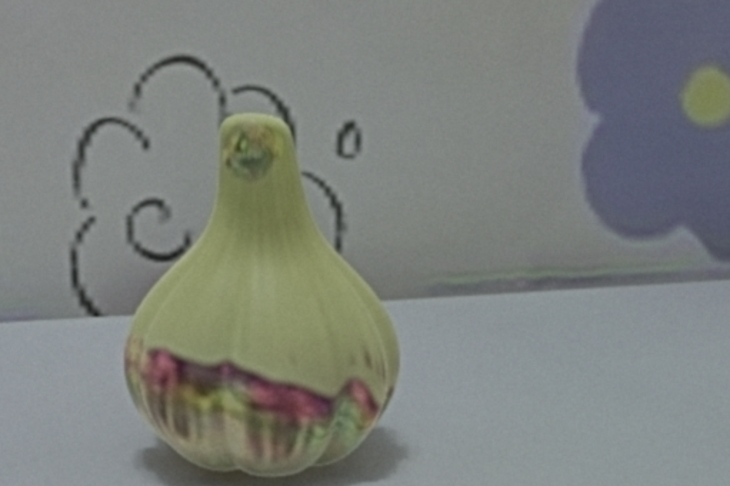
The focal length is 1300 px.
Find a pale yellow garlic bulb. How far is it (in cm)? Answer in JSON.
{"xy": [283, 373], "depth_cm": 26.9}
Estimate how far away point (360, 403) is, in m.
0.282
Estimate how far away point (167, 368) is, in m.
0.273
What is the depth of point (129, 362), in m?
0.286
